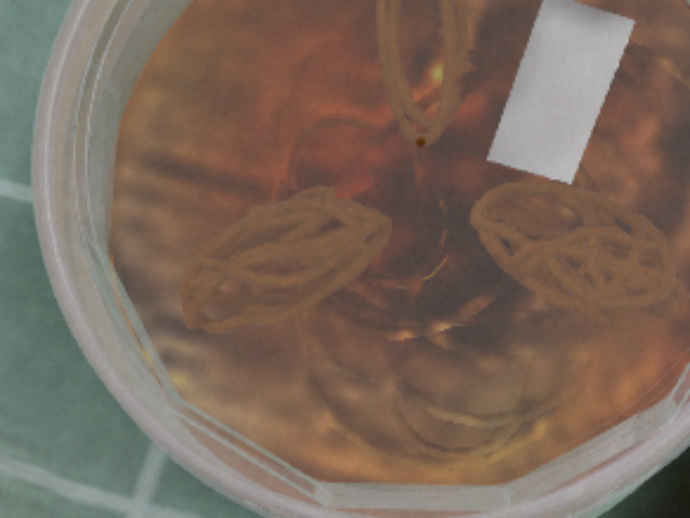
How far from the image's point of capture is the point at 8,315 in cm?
25.9

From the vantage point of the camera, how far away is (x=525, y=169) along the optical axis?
0.606ft

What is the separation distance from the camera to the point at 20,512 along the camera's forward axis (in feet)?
0.83

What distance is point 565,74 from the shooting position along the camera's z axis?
0.613 ft
